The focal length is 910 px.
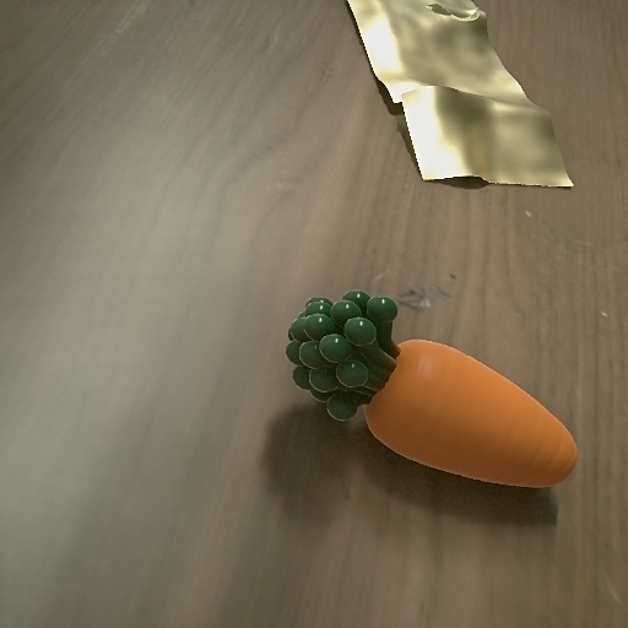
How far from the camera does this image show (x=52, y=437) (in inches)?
10.34

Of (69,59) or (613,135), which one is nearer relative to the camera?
(69,59)

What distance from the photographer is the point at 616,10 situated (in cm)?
56.5

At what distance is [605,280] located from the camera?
0.39 metres

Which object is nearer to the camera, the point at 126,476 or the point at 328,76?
the point at 126,476

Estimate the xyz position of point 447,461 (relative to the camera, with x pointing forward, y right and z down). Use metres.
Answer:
(0.279, 0.041, 0.045)

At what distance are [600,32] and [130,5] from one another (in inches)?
11.22

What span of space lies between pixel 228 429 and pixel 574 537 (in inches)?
4.68

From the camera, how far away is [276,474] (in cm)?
27.8

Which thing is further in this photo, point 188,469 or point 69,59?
point 69,59

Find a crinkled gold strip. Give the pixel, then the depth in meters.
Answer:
[451, 81], 0.451 meters

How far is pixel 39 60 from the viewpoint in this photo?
366 mm

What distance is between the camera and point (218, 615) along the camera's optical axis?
0.24m

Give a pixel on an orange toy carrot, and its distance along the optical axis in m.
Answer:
(409,409), 0.271 m

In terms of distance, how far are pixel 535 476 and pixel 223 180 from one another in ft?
0.53

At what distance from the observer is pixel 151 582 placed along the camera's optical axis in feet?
0.80

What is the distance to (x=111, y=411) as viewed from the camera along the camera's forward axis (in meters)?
0.27

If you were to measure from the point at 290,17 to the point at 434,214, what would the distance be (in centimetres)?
13.5

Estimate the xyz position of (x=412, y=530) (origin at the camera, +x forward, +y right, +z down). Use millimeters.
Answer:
(281, 30, 67)
